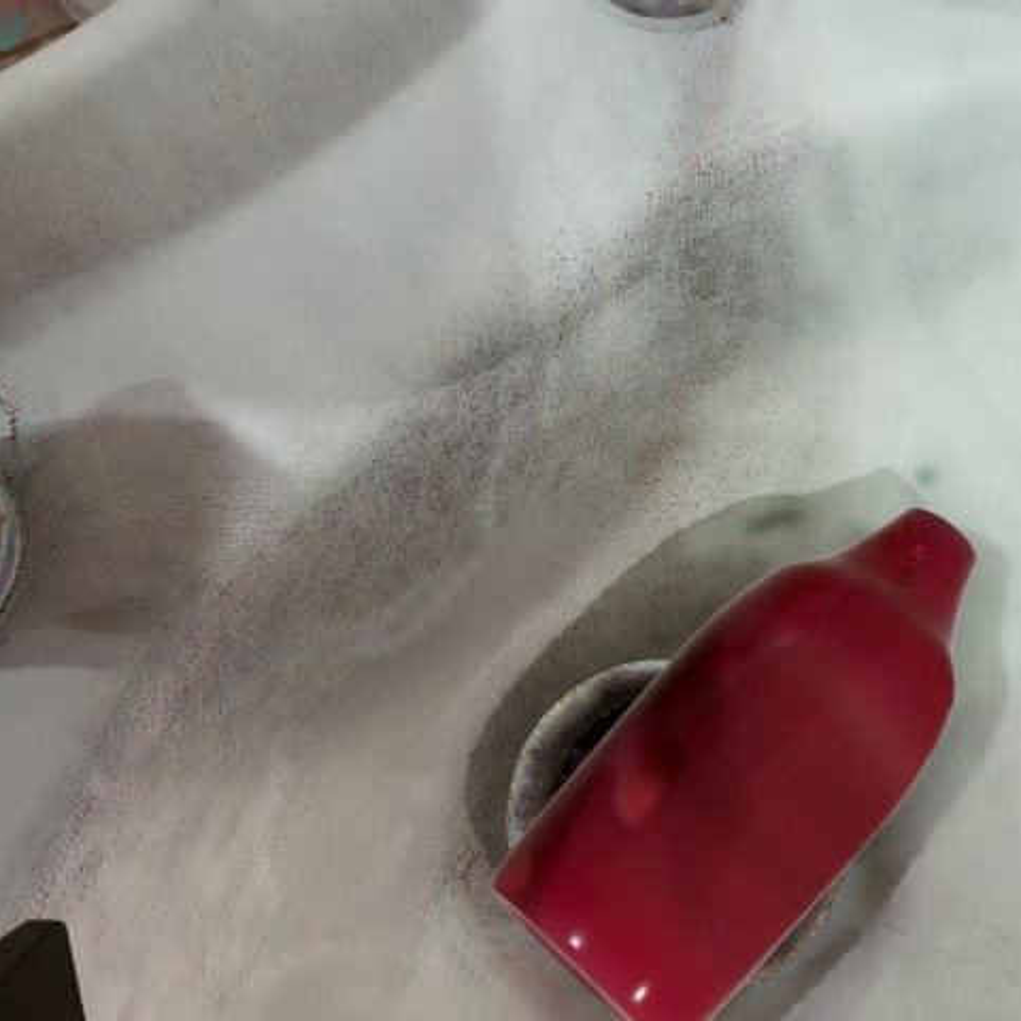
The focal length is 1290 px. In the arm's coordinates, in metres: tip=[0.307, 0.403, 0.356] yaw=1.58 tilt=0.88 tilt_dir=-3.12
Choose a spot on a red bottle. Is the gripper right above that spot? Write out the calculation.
Red bottle: pixel (724, 849)
Going straight down, the gripper lands: below the picture
Gap right in the picture ≈ 0.045 m
Gap up in the picture ≈ 0.057 m
Picture right, in the arm's axes = (cos(yaw), sin(yaw)) = (cos(1.58), sin(1.58)) = (-0.009, 1.000)
Picture up, in the arm's axes = (-sin(yaw), cos(yaw)) = (-1.000, -0.009)
Move = gap right · picture right + gap up · picture up = 0.045 · (-0.009, 1.000) + 0.057 · (-1.000, -0.009) = (-0.057, 0.044) m
Goal = tip + move = (0.307, 0.403) + (-0.057, 0.044) = (0.250, 0.447) m
Distance to move = √((-0.057)² + 0.044²) = 0.072 m
Lined up (within 0.02 m)? 0.072 ≥ 0.02, so no
